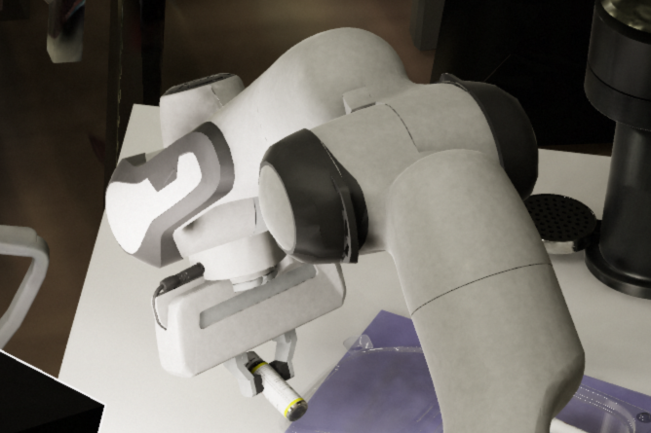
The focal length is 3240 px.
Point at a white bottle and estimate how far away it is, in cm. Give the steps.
Position in the image: (270, 381)
Endpoints: (251, 365), (302, 416)
Size in the image = √((302 − 251)² + (416 − 365)²) = 72 px
True size ≈ 6.6 cm
Depth = focal length × true size / size in the image = 3240 × 6.6 / 72 = 297.0 cm
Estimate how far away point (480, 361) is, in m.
2.313
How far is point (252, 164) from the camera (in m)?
2.613
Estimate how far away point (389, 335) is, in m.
3.205
